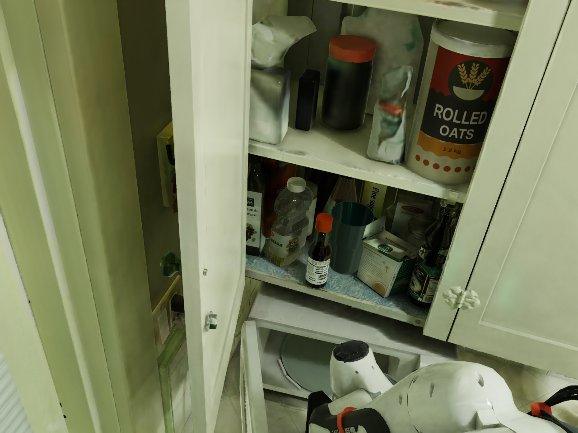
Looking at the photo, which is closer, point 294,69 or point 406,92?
point 406,92

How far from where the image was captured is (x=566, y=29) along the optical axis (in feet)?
2.288

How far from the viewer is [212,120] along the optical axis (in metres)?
0.608

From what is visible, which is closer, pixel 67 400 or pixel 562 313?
pixel 67 400

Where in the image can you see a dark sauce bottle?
(318, 268)

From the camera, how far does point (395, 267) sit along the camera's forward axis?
1059mm

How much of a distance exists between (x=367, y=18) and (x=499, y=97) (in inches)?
13.42

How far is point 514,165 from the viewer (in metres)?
0.820

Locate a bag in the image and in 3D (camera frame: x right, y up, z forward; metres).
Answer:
[285,33], at (-0.006, 0.307, 0.911)

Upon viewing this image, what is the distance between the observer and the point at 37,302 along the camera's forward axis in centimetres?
74.2

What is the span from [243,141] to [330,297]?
1.315 feet

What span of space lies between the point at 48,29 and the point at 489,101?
0.619 m

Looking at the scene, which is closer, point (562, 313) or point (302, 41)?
point (562, 313)

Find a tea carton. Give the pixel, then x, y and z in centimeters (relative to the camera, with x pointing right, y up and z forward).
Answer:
(389, 268), at (19.7, -10.3, 107.2)

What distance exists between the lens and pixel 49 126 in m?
0.575

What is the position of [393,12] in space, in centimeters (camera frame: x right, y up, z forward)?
(19.1, 37.1, 98.9)

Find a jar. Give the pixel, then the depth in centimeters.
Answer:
(346, 106), 100.8 centimeters

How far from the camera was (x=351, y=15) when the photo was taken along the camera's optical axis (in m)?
1.104

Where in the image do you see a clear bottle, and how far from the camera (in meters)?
[293,215], 1.069 meters

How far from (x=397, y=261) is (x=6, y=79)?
742 millimetres

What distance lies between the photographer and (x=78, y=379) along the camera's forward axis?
0.827 metres

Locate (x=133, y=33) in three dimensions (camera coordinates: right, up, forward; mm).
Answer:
(-186, 219, 650)
